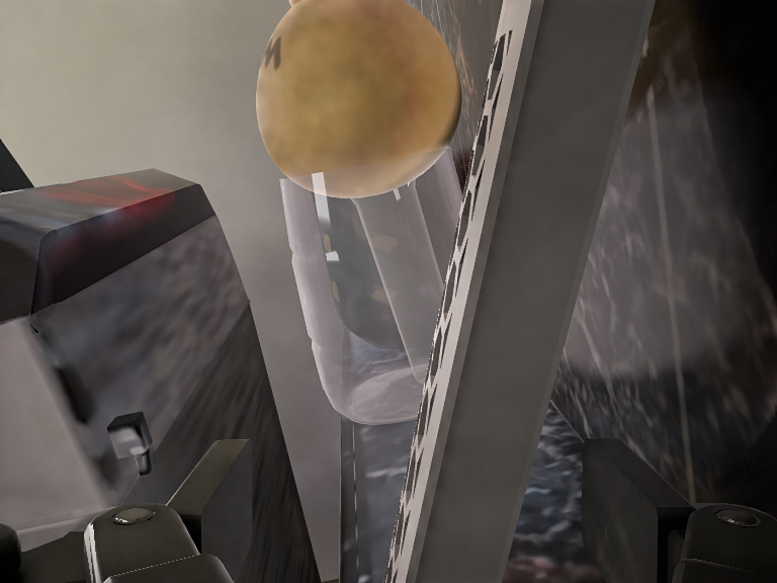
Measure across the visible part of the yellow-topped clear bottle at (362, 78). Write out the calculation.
True span ≈ 11.7 cm
Endpoints: (256, 94), (456, 65)
Span in pixels = sqrt((456 - 256)^2 + (94 - 65)^2) = 202 px
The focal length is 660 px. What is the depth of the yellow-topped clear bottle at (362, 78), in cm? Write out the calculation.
Depth = focal length * true span / span in pixels = 660 * 11.7 / 202 = 38.2 cm
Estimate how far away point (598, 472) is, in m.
0.120
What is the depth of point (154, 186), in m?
0.764
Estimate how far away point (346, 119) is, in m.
0.354
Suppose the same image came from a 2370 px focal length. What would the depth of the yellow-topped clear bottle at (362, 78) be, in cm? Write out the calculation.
Depth = focal length * true span / span in pixels = 2370 * 11.7 / 202 = 137.3 cm
